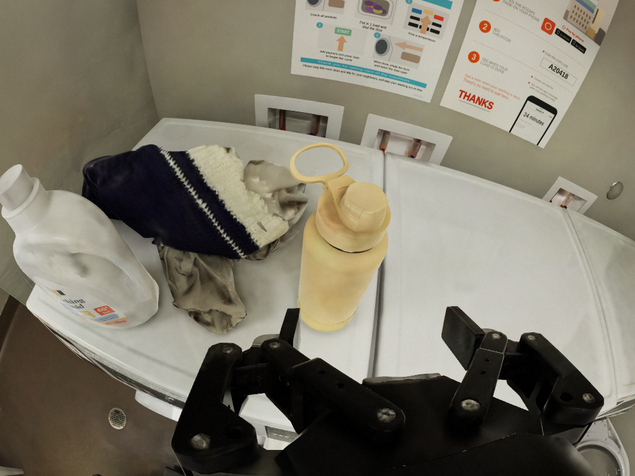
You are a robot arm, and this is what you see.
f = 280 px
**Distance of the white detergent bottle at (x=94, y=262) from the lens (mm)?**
278 millimetres.

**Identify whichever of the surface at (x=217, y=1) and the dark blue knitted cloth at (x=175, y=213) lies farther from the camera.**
The surface at (x=217, y=1).

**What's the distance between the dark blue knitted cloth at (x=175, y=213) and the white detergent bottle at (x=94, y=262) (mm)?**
152 millimetres.

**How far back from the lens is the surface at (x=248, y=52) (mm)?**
668 millimetres.

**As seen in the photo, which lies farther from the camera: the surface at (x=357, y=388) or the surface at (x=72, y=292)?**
The surface at (x=72, y=292).

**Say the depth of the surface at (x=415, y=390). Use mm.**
83 millimetres.

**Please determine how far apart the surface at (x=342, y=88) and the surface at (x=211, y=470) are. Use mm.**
832 millimetres.

